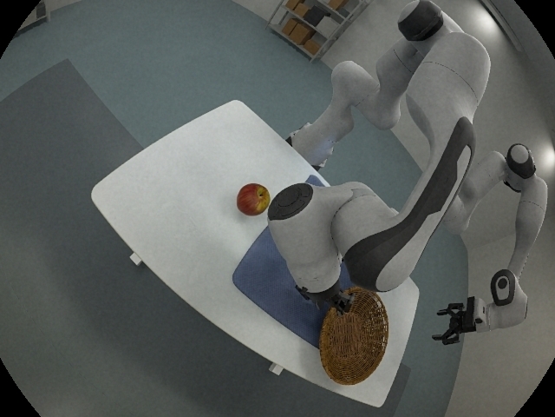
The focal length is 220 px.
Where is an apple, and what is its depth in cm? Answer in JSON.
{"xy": [251, 203], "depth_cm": 46.5}
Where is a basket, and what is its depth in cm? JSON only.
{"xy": [340, 360], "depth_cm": 47.6}
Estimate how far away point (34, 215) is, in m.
0.681
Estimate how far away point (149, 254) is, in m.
0.382
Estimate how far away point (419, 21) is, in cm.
20.6
